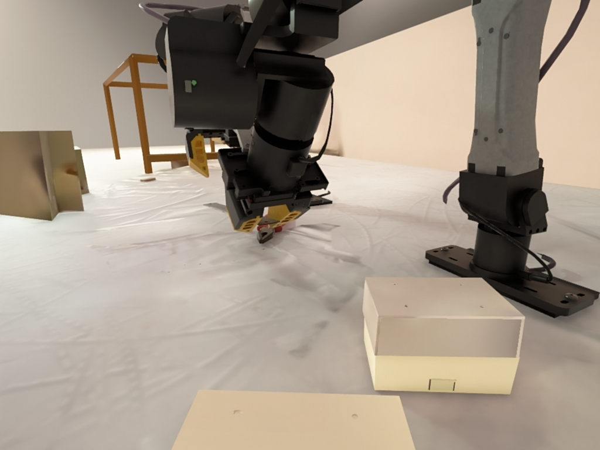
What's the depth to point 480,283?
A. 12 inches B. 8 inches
A
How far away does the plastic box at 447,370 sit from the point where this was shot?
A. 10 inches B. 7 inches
A
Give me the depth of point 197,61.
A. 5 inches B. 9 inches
B
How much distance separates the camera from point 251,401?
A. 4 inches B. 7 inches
B
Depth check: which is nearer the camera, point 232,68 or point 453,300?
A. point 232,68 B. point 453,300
A
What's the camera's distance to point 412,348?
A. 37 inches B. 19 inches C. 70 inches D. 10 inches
D
